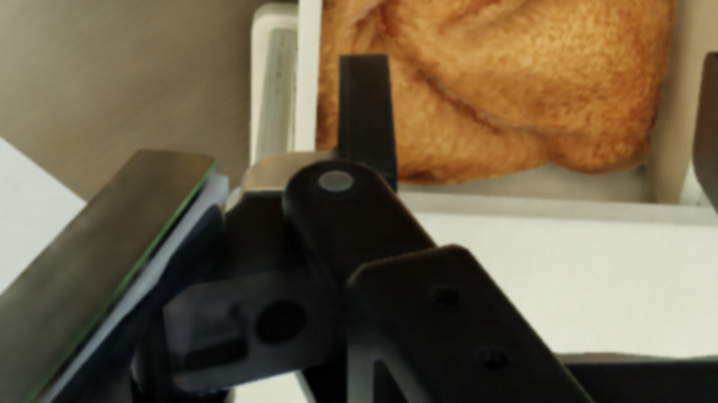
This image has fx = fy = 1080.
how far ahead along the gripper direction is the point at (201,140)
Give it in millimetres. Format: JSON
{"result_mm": 210}
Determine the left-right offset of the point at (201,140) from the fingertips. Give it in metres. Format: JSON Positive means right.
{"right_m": -0.086}
